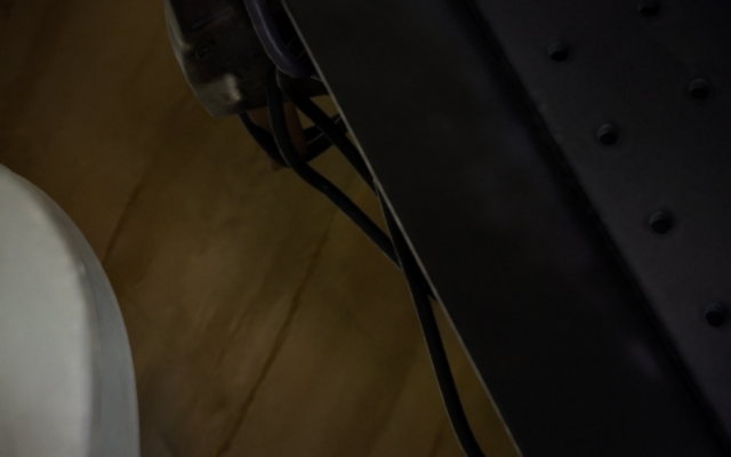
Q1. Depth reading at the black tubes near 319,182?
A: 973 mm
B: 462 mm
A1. B

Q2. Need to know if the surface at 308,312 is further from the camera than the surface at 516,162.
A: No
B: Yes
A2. B

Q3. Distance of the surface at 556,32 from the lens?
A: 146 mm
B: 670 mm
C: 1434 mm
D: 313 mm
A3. D

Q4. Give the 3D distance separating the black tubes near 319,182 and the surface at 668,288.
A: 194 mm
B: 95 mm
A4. A

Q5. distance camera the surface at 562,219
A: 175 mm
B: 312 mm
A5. B

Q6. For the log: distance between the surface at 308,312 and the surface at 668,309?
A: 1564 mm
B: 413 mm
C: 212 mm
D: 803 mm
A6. D

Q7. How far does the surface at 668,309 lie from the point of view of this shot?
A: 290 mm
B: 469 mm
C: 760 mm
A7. A

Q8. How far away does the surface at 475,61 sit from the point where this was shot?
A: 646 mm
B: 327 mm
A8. B

